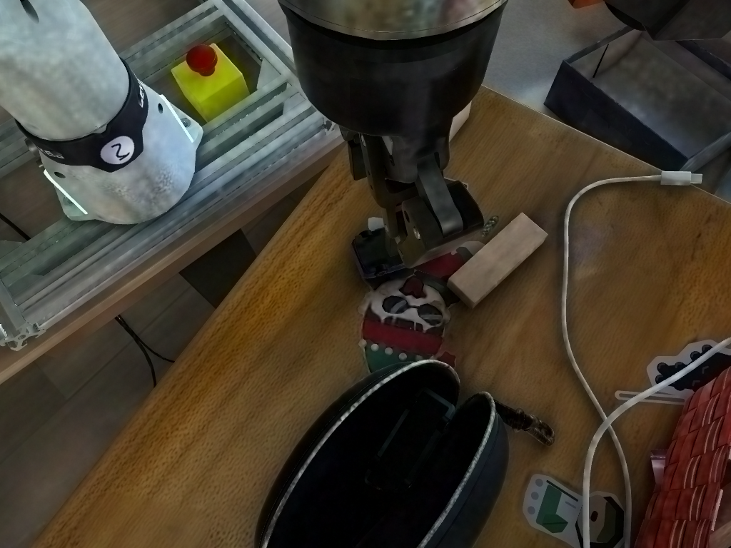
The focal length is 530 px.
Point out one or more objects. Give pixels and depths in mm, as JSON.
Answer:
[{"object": "wooden block", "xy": [490, 271], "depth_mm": 366}, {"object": "white cable", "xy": [678, 178], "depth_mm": 389}]

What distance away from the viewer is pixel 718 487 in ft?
0.810

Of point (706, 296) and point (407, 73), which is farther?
point (706, 296)

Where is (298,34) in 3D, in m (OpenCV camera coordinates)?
(-0.022, -0.078, 0.172)

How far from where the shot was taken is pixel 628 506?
1.049 feet

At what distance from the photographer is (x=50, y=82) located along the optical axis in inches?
16.96

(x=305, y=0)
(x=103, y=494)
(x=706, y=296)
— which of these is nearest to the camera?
(x=305, y=0)

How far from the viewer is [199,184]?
25.59 inches

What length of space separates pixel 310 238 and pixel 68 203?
38.5 centimetres

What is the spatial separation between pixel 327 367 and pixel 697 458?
220 mm

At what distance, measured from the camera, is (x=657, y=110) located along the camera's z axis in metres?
1.135

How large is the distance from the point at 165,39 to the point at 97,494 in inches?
24.43

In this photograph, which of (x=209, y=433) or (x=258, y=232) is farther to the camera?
(x=258, y=232)

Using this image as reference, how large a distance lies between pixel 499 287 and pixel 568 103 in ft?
2.789

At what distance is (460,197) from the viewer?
0.216 m

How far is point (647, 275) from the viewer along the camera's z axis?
375 mm

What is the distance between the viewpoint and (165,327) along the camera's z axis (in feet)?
4.443

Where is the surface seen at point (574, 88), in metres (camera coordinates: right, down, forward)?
(0.411, -0.366, 1.048)
